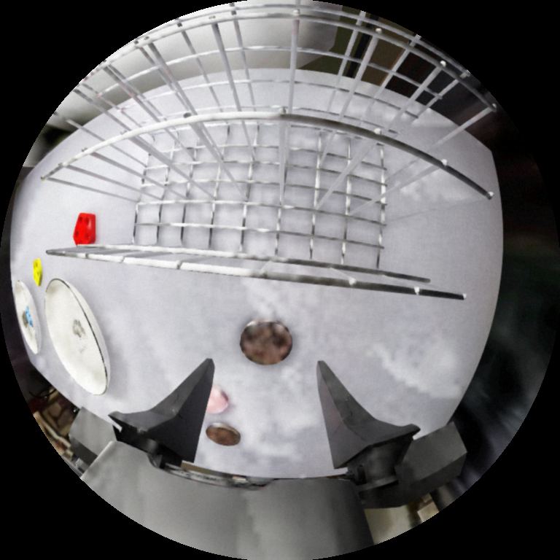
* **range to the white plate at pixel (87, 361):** 7 in.
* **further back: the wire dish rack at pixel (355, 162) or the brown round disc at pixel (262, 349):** The brown round disc.
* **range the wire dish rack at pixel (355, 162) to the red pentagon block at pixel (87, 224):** 11 in.
